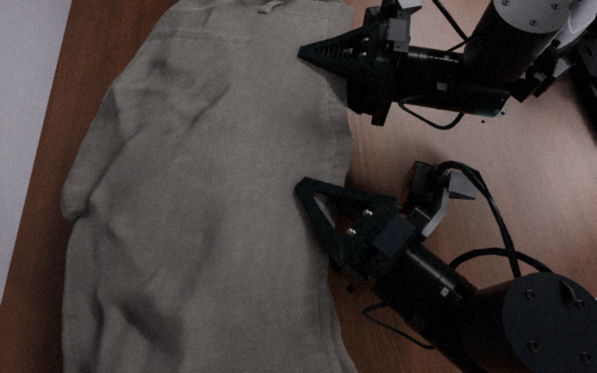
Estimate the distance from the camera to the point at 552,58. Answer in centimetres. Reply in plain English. Roughly 33.1 cm.
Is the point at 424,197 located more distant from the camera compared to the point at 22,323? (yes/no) no
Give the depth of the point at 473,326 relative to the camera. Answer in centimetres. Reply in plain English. That's 22.7 cm.
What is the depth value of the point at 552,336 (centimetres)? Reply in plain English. That's 19.3 cm.
